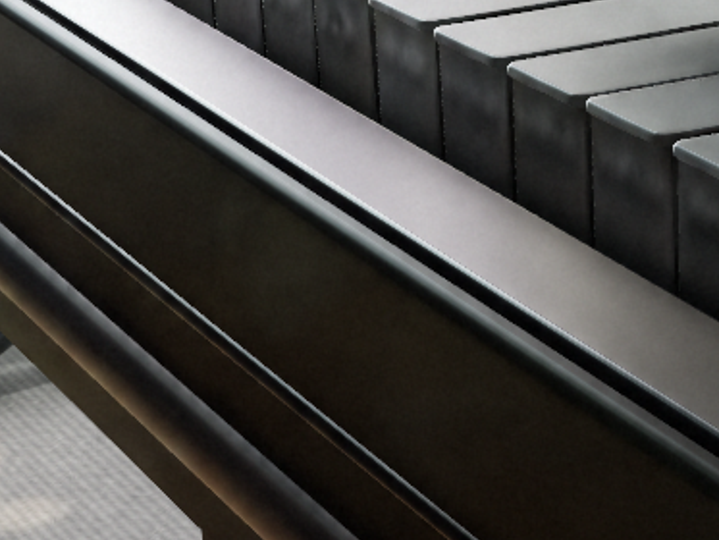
The distance between the camera and the spot at pixel column 691, row 236 comes out to 15 inches.
Measured point to point, the spot at pixel column 116, row 417 and the spot at pixel column 22, row 521 are 60 inches apart.
The distance of the spot at pixel column 130, row 523 from the spot at pixel column 249, row 436 is about 62 inches.
Between the spot at pixel column 27, row 184 and the spot at pixel column 417, row 384, the nearer to the camera turns out to be the spot at pixel column 417, row 384.
The depth at the spot at pixel column 130, row 523 is 81 inches.
From where the picture was taken, the spot at pixel column 249, row 436 is about 19 inches away.
In terms of distance to the camera, between the spot at pixel column 116, row 417 and the spot at pixel column 22, row 521 the larger belongs to the spot at pixel column 22, row 521.
The vector from the spot at pixel column 691, row 236 to the spot at pixel column 417, row 384 has a length of 2 inches.
